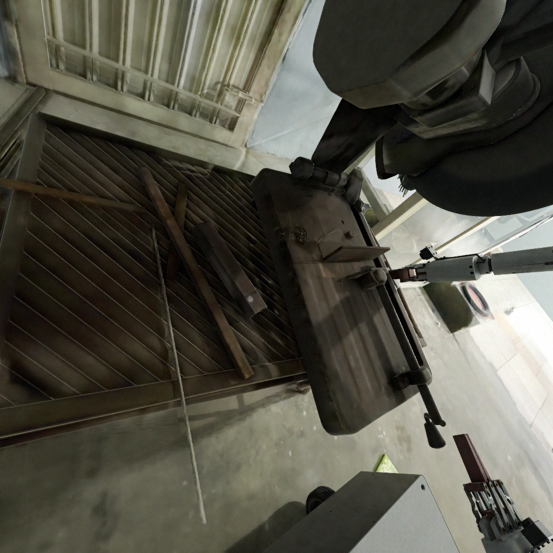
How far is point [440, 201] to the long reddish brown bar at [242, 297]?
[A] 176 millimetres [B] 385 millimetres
[B] 385 millimetres
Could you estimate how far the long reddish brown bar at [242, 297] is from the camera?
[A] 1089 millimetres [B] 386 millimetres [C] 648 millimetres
[B] 386 millimetres
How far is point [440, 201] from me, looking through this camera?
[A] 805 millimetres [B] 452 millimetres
[B] 452 millimetres
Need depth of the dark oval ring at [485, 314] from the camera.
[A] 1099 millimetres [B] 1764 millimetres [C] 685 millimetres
[B] 1764 millimetres
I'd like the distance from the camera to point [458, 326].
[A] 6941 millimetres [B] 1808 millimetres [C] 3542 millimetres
[B] 1808 millimetres
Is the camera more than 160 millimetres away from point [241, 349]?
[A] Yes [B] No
[A] Yes
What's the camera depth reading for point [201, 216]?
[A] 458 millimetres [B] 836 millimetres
[A] 458 millimetres
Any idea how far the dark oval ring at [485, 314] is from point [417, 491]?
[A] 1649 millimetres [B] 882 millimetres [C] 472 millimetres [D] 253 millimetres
[A] 1649 millimetres
